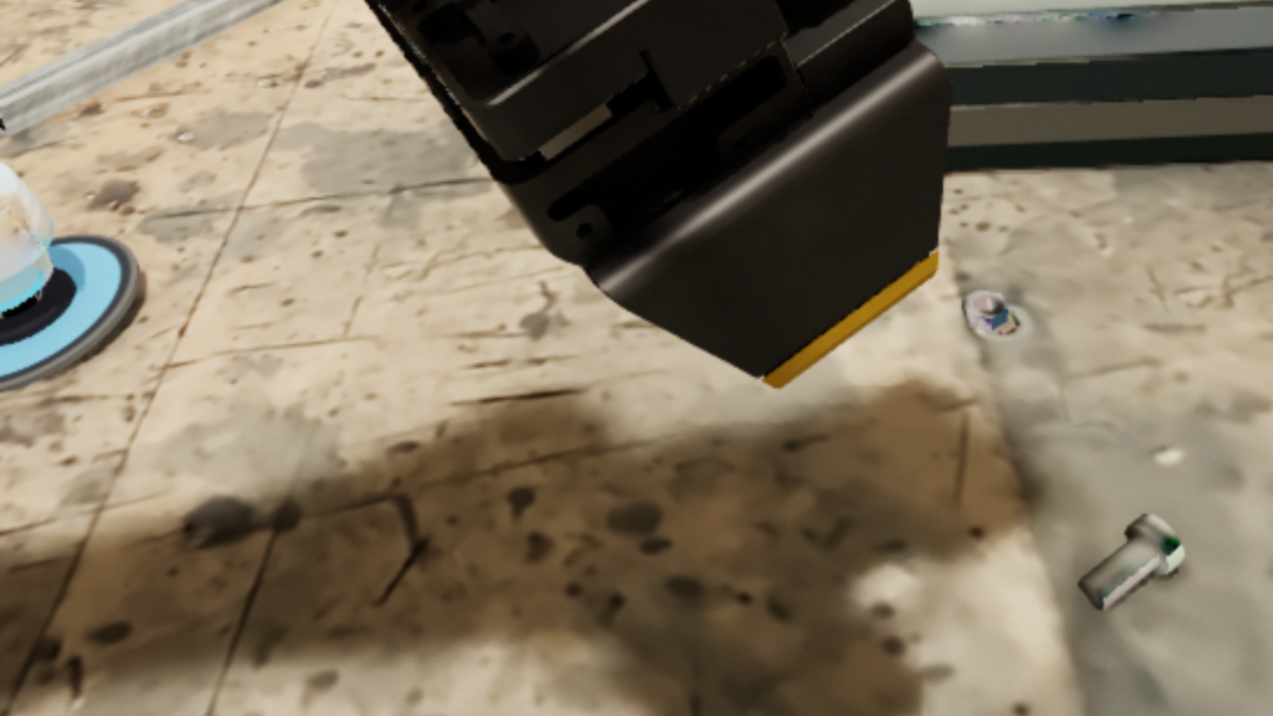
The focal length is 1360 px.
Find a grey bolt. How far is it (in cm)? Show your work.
Pixel: (1130, 566)
Edges: (1092, 606), (1170, 527)
Size in the image = √((1170 − 1092)² + (606 − 527)²) = 111 px
True size ≈ 3.4 cm
Distance from the camera = focal length × true size / size in the image = 1360 × 3.4 / 111 = 41.7 cm
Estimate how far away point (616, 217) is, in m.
0.20
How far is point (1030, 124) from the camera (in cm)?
58.9
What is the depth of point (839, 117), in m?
0.20
